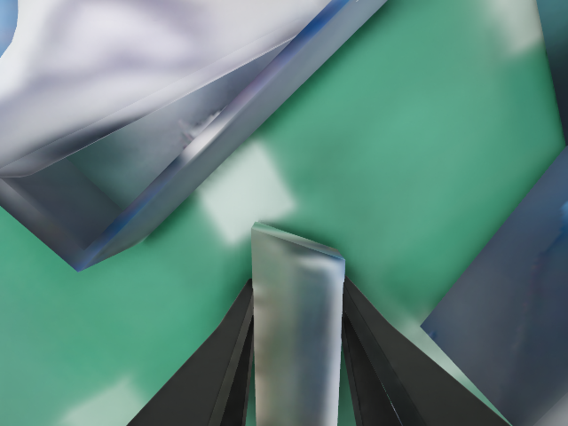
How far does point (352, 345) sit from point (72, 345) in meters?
0.136

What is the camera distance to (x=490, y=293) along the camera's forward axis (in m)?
0.101

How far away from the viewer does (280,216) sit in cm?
11.2

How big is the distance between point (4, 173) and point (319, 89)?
111 millimetres

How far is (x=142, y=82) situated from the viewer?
6.8 cm

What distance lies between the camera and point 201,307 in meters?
0.118

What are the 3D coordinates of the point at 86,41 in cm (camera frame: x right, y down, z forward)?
(-5.0, -4.4, 6.2)

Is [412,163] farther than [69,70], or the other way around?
[412,163]

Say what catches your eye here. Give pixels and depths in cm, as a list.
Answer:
- grey rectangular bar [304, 269]: 9.8 cm

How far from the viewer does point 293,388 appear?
0.350 ft

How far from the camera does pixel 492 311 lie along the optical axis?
0.096 metres

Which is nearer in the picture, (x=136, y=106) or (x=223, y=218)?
(x=136, y=106)

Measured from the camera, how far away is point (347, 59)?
103mm

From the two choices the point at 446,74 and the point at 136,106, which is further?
the point at 446,74

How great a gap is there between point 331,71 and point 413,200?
68 mm

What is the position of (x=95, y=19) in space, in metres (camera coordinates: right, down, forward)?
(-0.046, -0.047, 0.059)

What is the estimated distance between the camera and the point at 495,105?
0.349 ft

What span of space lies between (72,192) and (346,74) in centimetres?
11.9
